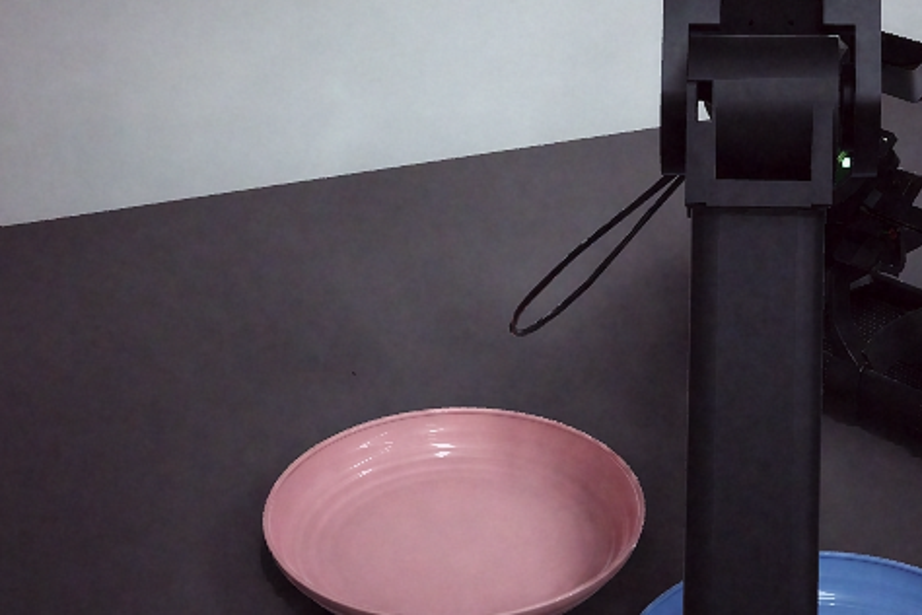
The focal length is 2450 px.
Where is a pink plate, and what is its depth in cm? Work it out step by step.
Position in the image: (487, 551)
Edges: (264, 510), (645, 510)
Size in the image = 645 − 264 = 381 px
Real size ≈ 20.0 cm
Depth = focal length × real size / size in the image = 2450 × 20.0 / 381 = 128.6 cm
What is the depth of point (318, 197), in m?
1.664
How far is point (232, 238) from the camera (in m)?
1.610
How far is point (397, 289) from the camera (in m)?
1.549
